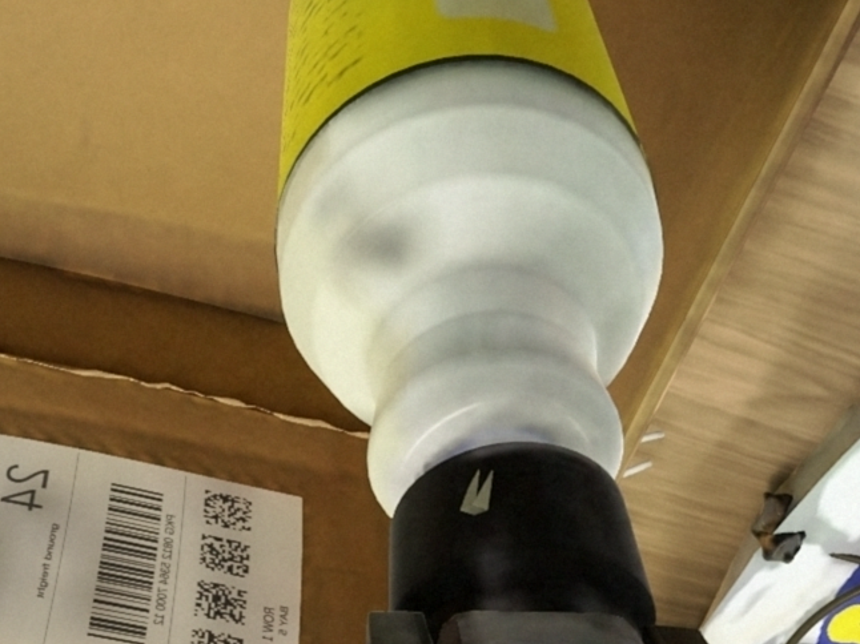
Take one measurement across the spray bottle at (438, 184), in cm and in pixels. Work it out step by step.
True span ≈ 6.2 cm
Endpoints: (277, 212), (643, 149)
Span in pixels = sqrt((643 - 277)^2 + (212 - 149)^2) = 371 px
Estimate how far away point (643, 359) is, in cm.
35.3
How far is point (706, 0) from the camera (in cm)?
37.0
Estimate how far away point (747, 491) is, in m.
0.72
